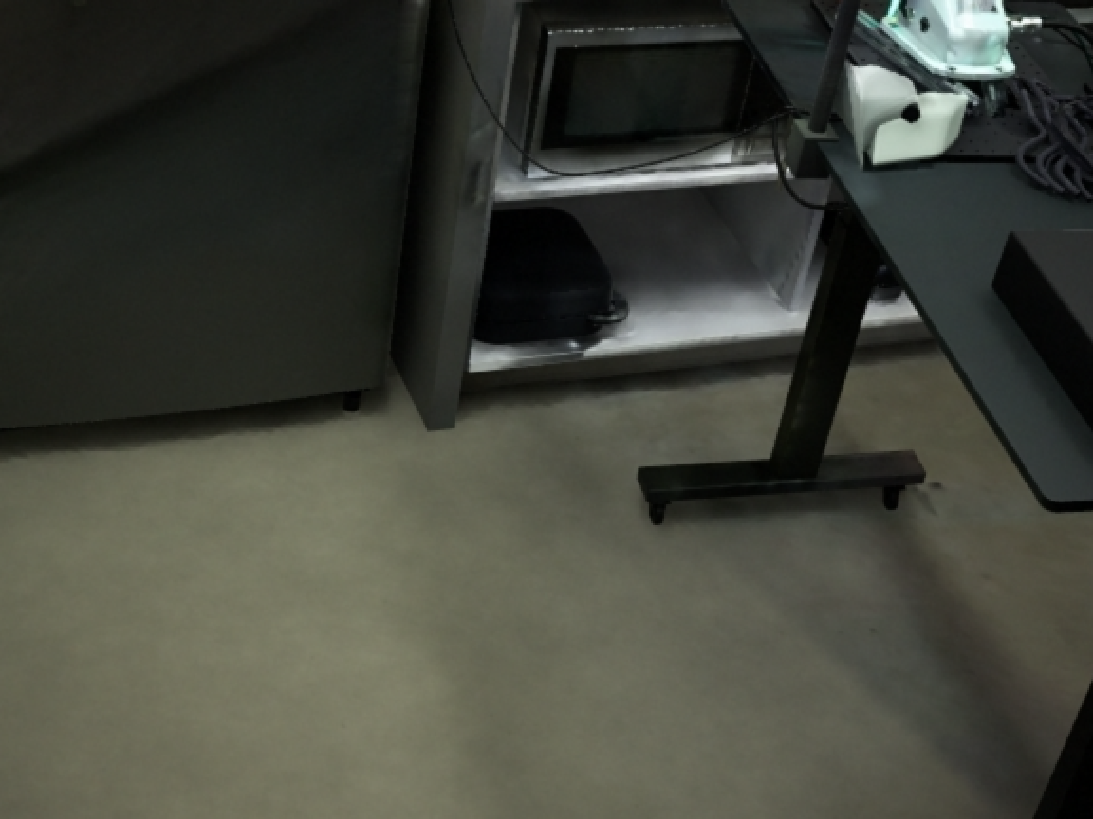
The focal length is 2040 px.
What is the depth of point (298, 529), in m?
3.50
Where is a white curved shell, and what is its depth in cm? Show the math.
Pixel: (923, 120)
Endpoints: (883, 164), (907, 77)
Size in pixels = √((907 − 883)² + (164 − 77)²) = 90 px
True size ≈ 12.7 cm
Distance = focal length × true size / size in pixels = 2040 × 12.7 / 90 = 287.9 cm
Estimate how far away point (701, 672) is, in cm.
337.3
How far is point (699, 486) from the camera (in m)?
3.62
